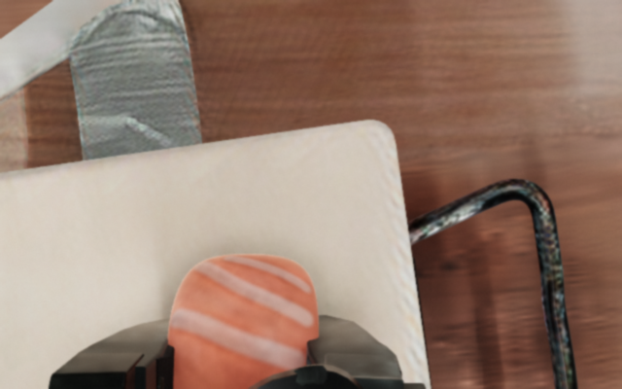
[INFO] depth of the drawer near (548, 237): 249 mm
[INFO] point (62, 59) z-depth: 291 mm
[INFO] distance camera to point (437, 375): 296 mm
